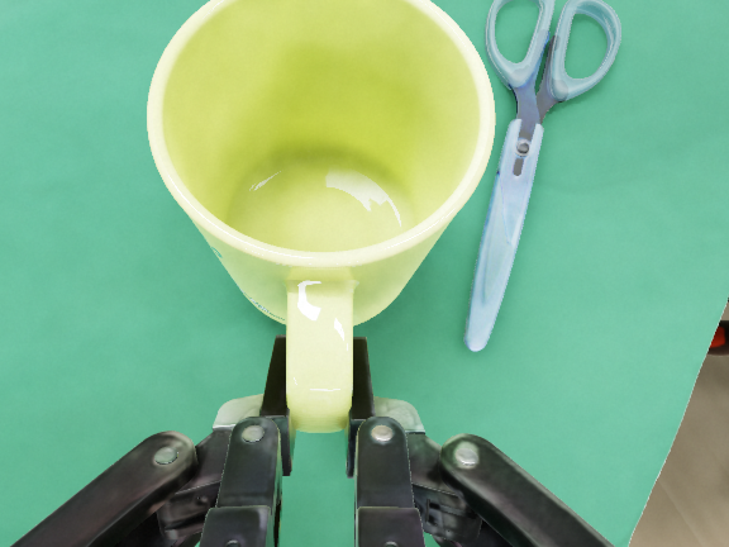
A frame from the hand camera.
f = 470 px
[request] What's the camera depth reading for the blue scissors @ (522,76)? Tell me briefly.
[reply] About 23.2cm.
[request] If I'm looking through this camera, how far away is the yellow cup @ (399,138)? Tell me briefly.
[reply] Its depth is about 18.2cm.
[request] At what distance from the camera does the spot at (496,44) appear? Tell me briefly.
[reply] About 24.1cm.
[request] Could you estimate how far the spot at (677,120) is from the camera? Tell me briefly.
[reply] 24.2cm.
